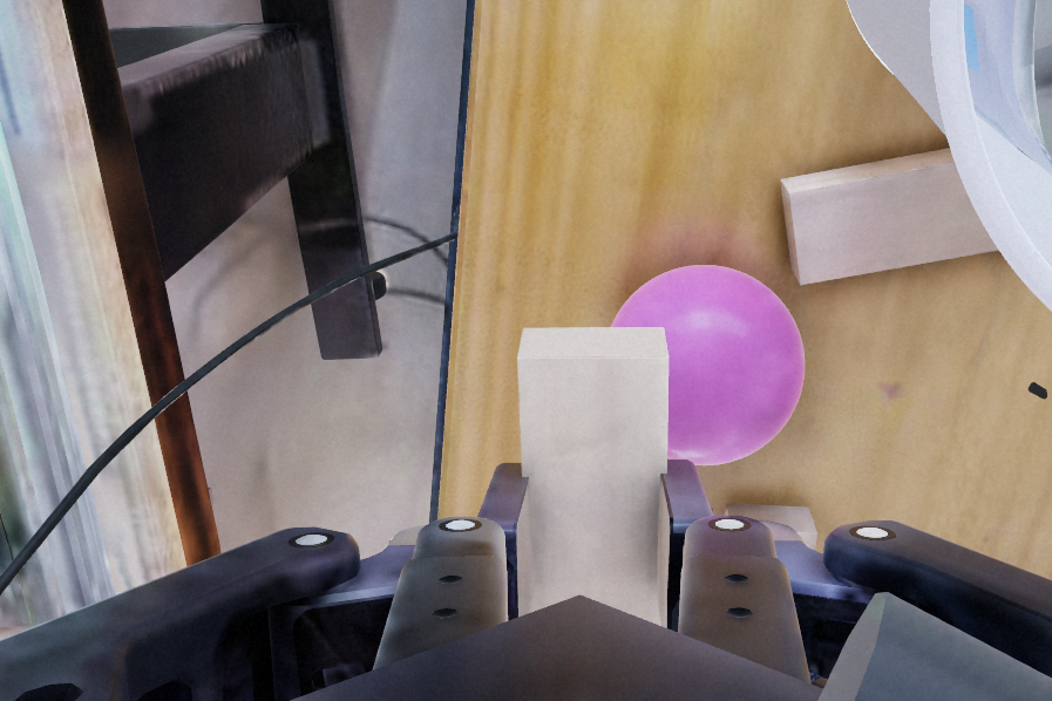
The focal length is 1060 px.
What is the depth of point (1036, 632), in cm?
11.0
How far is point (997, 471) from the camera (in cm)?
30.2
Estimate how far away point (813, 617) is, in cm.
13.4
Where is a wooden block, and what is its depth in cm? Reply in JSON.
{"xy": [871, 198], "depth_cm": 25.7}
